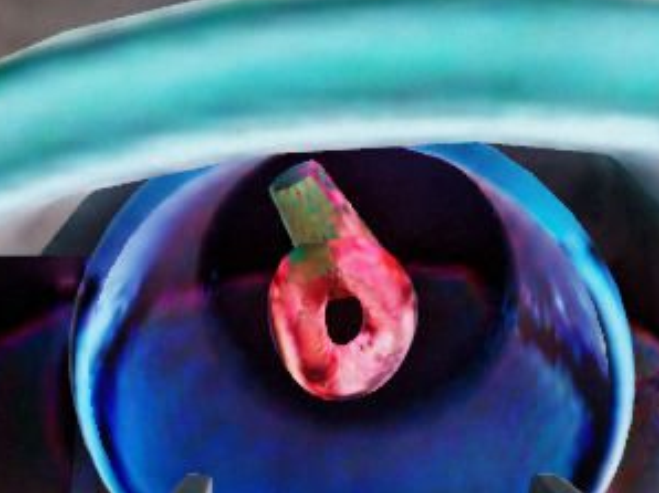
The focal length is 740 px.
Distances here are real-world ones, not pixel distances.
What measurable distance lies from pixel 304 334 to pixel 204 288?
2.6 centimetres

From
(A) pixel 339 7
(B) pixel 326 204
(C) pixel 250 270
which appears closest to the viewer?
(A) pixel 339 7

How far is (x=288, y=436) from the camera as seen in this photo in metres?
0.16

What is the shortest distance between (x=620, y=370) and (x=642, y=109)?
55mm

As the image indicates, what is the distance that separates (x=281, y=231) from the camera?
0.549 feet

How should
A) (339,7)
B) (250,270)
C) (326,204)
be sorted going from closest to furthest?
(339,7) < (326,204) < (250,270)

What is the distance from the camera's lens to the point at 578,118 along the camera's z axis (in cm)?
6.3

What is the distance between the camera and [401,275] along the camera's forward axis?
15.8 cm

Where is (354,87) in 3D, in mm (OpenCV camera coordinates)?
(2, -13, 61)

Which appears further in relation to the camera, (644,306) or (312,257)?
(644,306)

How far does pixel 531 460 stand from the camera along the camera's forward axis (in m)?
0.13

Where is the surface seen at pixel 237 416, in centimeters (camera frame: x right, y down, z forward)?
(-2.0, 3.7, 15.8)

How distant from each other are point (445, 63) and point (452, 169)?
10.4 cm

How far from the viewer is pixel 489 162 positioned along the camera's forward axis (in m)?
0.10

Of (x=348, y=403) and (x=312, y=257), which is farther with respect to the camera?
(x=348, y=403)

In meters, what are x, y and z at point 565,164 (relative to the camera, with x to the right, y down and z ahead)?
(0.054, -0.019, 0.174)

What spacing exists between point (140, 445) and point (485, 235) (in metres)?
0.09

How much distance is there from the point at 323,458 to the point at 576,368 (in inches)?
2.44

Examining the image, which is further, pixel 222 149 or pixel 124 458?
pixel 124 458

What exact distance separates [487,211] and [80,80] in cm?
11.9

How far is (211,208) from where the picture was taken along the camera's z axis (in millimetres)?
151

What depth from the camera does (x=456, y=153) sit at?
0.329ft

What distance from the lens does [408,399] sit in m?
0.18
